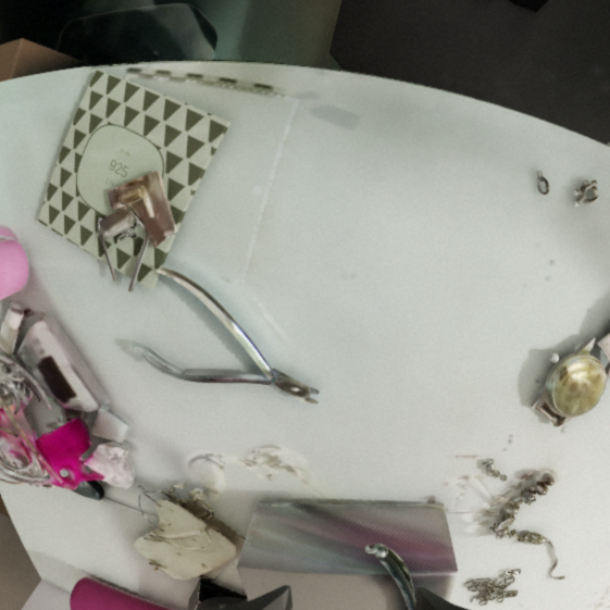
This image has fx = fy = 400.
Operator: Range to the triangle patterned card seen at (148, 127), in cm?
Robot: The estimated depth of the triangle patterned card seen at (148, 127) from the camera is 18.0 cm.
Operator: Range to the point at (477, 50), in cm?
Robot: The estimated depth of the point at (477, 50) from the camera is 58.2 cm.
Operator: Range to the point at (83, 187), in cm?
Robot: The estimated depth of the point at (83, 187) from the camera is 19.3 cm.
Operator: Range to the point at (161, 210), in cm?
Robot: The estimated depth of the point at (161, 210) from the camera is 18.6 cm.
